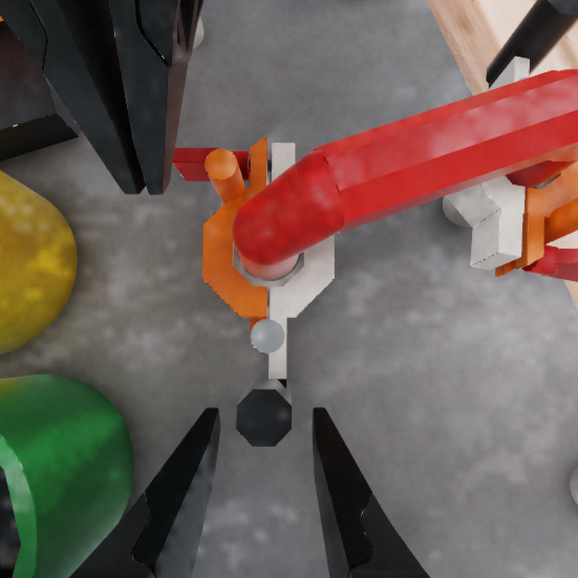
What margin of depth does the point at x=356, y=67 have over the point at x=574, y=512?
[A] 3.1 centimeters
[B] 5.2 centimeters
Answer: [A]
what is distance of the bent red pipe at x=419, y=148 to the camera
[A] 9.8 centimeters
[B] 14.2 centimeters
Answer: [A]
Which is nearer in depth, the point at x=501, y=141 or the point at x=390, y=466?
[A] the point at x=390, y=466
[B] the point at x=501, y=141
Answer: [B]
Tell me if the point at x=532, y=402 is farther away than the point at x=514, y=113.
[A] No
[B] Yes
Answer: [B]
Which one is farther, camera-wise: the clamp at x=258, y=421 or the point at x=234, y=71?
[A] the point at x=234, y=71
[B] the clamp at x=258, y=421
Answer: [A]
